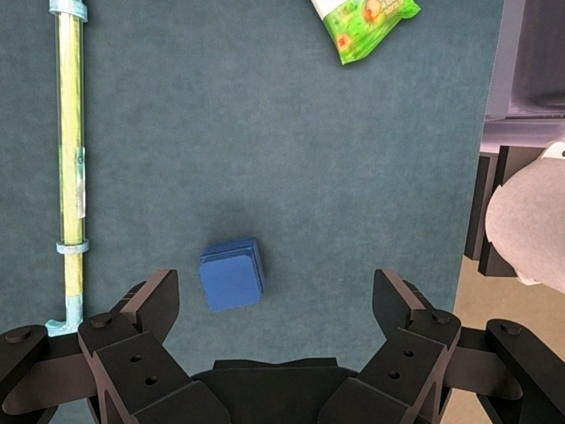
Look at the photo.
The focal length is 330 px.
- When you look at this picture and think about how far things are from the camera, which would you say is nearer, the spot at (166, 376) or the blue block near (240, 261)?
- the spot at (166, 376)
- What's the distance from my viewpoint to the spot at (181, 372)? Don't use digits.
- seventy millimetres
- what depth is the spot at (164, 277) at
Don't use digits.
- one hundred thirty-one millimetres
